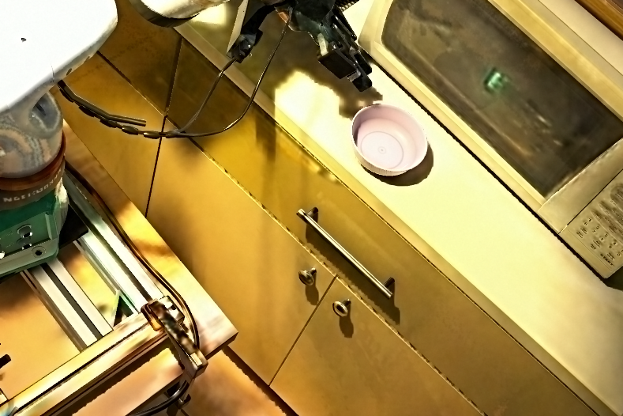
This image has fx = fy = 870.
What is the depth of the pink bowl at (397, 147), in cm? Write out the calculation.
True size ~ 11.0 cm
Edge pixels: (351, 139), (427, 139)
Size in the image = 427 - 351 = 76 px
Distance from the camera = focal length * true size / size in the image = 870 * 11.0 / 76 = 125.9 cm
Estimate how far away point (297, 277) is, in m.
1.513
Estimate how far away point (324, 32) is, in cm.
115.3
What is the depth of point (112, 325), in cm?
112.5
